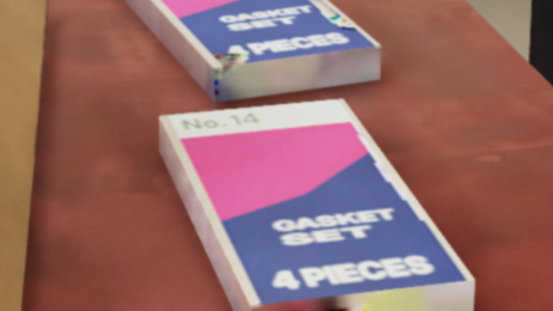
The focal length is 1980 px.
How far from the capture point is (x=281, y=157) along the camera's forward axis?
3.126ft

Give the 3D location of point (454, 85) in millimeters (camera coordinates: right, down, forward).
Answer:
(98, -39, 1096)

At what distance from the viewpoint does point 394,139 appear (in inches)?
40.41

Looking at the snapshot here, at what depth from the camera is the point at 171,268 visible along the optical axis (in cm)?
89.2

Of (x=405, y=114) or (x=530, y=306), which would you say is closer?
(x=530, y=306)

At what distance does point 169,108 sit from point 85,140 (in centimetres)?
6.0

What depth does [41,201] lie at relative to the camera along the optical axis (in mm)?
960

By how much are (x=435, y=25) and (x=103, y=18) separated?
0.201 metres

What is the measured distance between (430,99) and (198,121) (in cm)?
14.8

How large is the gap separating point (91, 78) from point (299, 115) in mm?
161

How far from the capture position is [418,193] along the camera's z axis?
96.4 centimetres

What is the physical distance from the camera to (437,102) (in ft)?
3.521

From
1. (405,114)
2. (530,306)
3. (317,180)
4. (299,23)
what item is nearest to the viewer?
(530,306)

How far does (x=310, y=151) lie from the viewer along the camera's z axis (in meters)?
0.959

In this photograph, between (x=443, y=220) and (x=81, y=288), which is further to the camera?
(x=443, y=220)

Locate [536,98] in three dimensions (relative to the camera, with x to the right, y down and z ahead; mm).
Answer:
(142, -31, 1077)

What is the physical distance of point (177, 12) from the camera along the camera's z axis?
114.7 centimetres

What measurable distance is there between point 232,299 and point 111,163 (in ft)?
0.572

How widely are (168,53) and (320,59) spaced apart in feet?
0.351

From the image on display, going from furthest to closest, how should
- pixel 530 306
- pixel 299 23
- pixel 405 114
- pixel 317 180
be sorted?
pixel 299 23, pixel 405 114, pixel 317 180, pixel 530 306

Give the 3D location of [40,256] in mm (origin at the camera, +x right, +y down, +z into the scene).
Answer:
(-108, 46, 904)

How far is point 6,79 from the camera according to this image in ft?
3.337

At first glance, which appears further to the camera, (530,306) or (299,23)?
(299,23)
